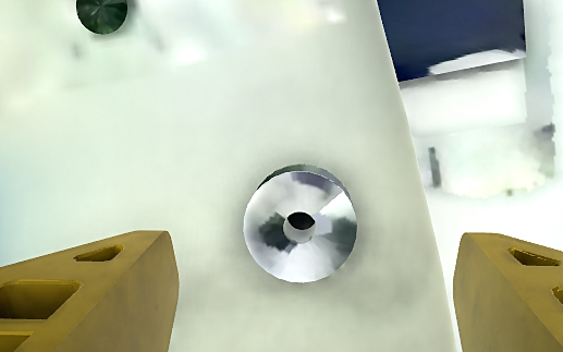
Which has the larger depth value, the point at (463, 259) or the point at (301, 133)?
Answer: the point at (301, 133)
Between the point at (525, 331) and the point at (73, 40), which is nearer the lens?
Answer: the point at (525, 331)
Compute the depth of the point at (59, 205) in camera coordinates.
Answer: 5.1 inches
